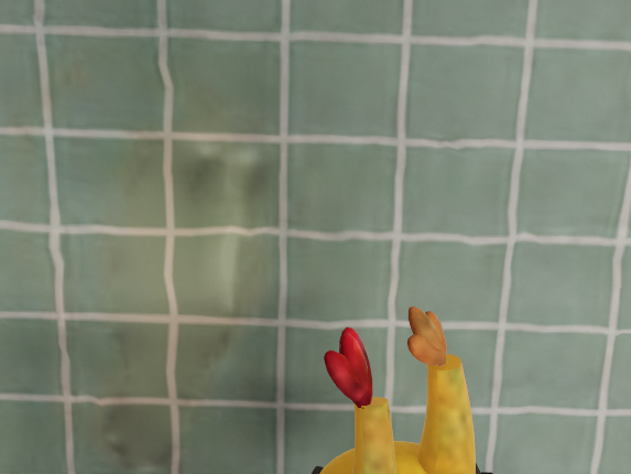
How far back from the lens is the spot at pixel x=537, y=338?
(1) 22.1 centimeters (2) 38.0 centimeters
1
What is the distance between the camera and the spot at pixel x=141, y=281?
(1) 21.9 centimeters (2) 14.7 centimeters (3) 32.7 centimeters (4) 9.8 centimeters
1
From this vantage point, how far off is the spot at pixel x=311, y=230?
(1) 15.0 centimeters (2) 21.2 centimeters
2
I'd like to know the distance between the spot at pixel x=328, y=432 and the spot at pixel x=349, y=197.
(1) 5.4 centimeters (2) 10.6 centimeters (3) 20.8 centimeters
2
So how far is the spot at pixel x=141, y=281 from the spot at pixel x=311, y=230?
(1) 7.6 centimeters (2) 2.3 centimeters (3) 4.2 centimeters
1
